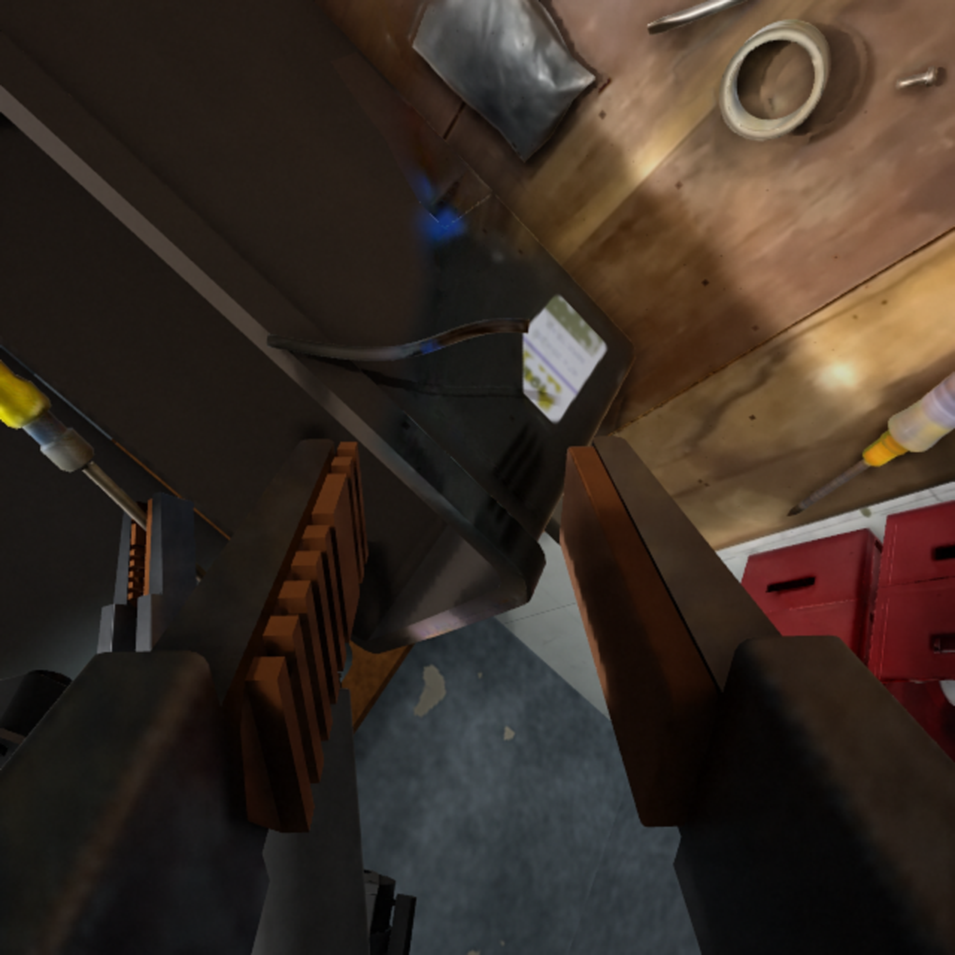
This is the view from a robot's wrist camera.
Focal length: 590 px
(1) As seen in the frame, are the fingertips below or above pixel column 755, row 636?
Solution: above
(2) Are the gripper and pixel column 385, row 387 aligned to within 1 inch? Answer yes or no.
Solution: no
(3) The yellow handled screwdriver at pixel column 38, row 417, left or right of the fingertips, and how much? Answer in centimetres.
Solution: left: 13.4 centimetres
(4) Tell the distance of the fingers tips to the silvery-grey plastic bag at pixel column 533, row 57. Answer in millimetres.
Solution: about 292 millimetres
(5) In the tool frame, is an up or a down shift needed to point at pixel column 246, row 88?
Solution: up
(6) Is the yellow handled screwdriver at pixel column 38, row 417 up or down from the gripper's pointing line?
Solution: down
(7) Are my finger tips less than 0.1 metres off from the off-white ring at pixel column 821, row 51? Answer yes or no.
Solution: no
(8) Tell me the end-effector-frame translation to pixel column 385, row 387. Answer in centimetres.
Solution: left: 3.1 centimetres, down: 4.8 centimetres, forward: 17.9 centimetres
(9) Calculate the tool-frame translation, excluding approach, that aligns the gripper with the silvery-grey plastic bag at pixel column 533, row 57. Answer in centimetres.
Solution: right: 4.0 centimetres, up: 8.3 centimetres
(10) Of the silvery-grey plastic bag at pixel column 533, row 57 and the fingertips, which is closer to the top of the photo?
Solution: the silvery-grey plastic bag at pixel column 533, row 57
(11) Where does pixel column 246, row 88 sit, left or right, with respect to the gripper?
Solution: left
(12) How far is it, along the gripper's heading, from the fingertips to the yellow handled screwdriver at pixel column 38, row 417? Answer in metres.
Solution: about 0.116 metres
